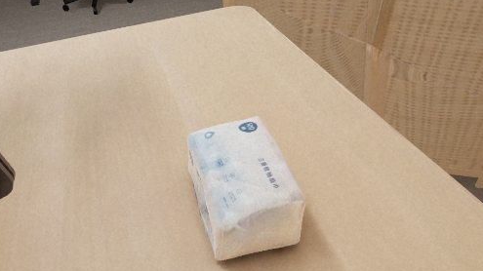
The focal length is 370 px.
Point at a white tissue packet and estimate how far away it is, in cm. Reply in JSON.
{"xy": [269, 203], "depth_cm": 33.0}
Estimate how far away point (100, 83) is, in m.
0.690
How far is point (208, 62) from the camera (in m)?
0.719
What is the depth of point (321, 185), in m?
0.446
